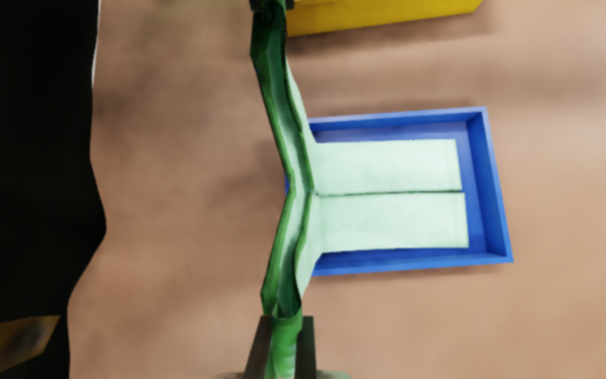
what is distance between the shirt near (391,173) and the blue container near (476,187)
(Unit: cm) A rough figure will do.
14

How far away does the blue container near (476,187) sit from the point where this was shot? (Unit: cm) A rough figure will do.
36

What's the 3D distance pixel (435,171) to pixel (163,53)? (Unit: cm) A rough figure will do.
49

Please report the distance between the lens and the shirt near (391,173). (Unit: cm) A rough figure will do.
36

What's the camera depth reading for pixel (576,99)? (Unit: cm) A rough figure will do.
39

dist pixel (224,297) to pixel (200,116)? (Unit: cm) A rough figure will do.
29

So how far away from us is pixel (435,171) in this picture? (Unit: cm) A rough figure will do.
36

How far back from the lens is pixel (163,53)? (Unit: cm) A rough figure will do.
40

